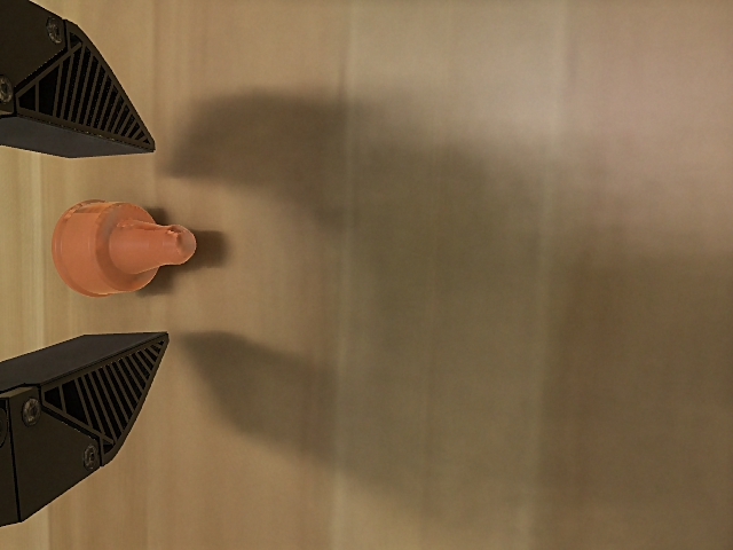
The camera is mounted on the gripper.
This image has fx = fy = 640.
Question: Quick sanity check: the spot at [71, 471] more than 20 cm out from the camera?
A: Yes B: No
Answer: B

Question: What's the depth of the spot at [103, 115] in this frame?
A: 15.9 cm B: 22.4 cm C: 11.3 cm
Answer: A

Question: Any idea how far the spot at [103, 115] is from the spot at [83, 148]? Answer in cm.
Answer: 1.8 cm

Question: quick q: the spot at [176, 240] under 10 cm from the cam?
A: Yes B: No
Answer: B

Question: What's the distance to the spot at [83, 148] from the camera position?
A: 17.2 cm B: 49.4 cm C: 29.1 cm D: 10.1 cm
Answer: A

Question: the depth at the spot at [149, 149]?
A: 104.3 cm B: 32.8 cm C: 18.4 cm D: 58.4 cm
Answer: C

